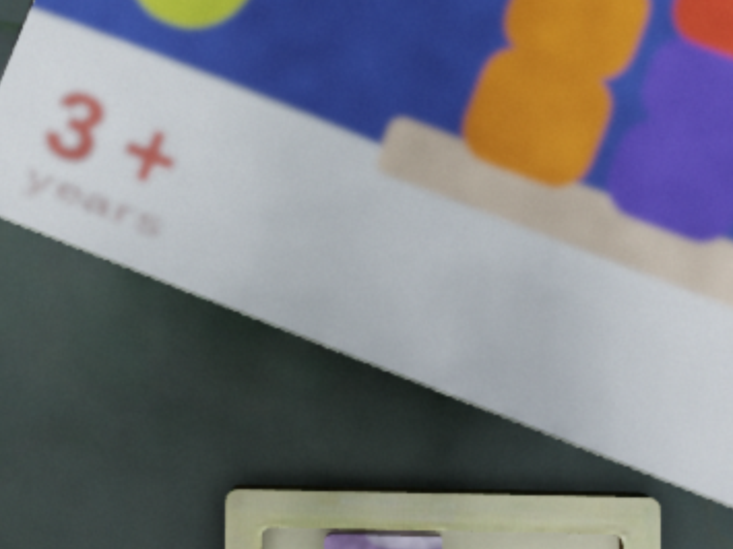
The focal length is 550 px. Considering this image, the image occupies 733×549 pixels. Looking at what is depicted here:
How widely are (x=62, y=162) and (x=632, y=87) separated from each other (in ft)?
0.306

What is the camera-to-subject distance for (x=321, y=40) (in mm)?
91

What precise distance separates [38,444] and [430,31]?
137 millimetres

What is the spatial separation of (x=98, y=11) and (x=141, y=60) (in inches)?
0.44

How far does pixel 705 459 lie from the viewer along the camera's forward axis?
88 mm

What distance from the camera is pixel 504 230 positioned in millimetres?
90

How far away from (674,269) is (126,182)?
8.9 centimetres

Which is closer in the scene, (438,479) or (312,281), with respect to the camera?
(312,281)

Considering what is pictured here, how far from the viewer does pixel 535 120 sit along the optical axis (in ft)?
0.299

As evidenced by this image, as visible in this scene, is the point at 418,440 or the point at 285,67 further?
the point at 418,440

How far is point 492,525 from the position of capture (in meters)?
0.136

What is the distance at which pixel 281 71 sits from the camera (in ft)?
0.296

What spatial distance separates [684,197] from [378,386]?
3.22 inches

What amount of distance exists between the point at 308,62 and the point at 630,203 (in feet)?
0.185

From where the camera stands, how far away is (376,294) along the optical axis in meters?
0.088

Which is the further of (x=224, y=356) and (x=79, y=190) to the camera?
(x=224, y=356)

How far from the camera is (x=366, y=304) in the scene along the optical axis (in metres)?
0.088

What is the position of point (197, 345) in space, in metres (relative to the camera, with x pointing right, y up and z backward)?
(-0.045, -0.019, -0.142)

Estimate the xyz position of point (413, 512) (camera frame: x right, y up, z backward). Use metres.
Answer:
(0.012, -0.060, -0.136)

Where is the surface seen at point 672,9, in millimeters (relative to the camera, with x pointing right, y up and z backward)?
(49, 42, -94)

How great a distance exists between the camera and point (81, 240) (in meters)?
0.087
